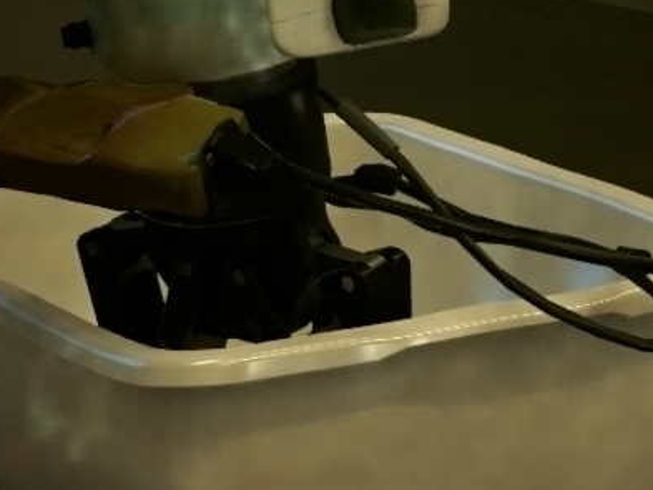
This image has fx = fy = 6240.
[request] How far is the point at [145, 246] from me, looking through this camera?
[reply] Approx. 2.32 m
[request] Taking depth into account, what's the distance between the point at [288, 112] and the point at [160, 132]?
[reply] Approx. 0.09 m
[request] Please tell me the depth of the point at [248, 243] as seen from the camera.
[reply] Approx. 2.28 m
